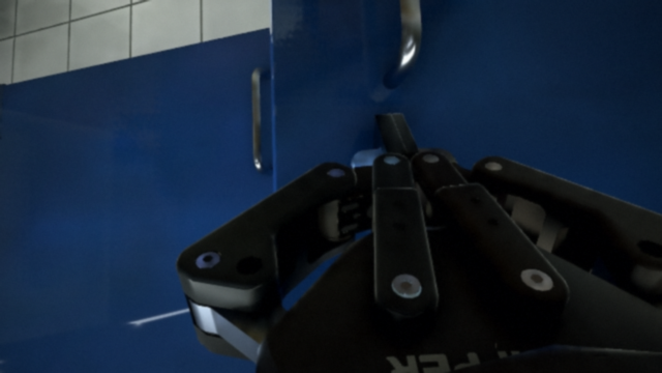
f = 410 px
Prompt: Which way to the surface at (312, 12) from the tool tip, left or right?
Response: That's left.

Prompt: How far forward of the tool tip is the surface at (312, 12), along the tool axis (centimeters)?
Response: Approximately 3.7 cm.

Prompt: what's the side-to-side gap from the fingers to the surface at (267, 47)
Answer in centimeters.
Response: 8.1 cm left, roughly.

Prompt: Is the target, the surface at (237, 209), left or right of where the fingers are?
Response: The surface at (237, 209)? left.

